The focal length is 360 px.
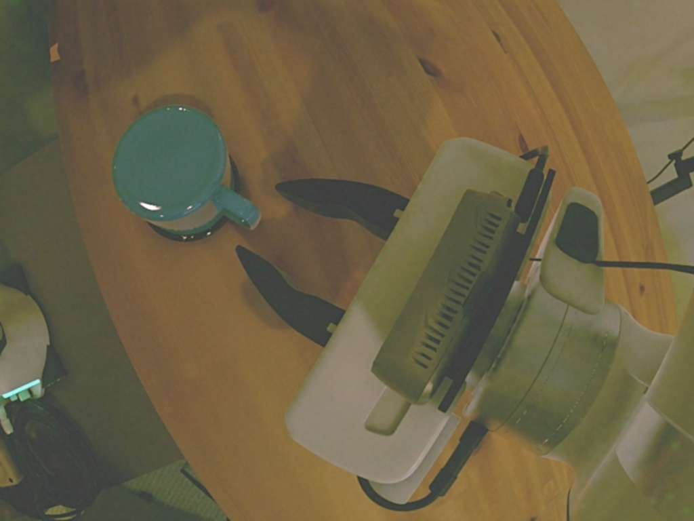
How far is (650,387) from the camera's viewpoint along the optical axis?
0.265 feet

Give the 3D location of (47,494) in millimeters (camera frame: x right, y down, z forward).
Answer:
(-436, 339, 303)

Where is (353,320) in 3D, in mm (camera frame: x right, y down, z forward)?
(3, 31, 181)

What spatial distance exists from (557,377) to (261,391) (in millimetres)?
235

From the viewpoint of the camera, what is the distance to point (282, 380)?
28.7 cm

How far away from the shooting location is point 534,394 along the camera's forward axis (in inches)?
4.85

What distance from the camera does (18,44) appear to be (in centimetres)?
39.4

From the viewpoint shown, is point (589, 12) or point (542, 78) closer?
point (542, 78)

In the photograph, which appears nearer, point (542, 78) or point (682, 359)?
point (682, 359)

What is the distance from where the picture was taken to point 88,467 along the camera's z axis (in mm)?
330

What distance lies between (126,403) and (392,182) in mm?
437

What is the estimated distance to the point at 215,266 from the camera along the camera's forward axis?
280mm

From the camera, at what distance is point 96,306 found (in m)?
0.389

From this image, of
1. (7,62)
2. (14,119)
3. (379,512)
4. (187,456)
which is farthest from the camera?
(14,119)

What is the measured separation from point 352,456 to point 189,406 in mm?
178

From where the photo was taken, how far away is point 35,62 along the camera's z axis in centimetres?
47.0

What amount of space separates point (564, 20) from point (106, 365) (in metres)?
0.876

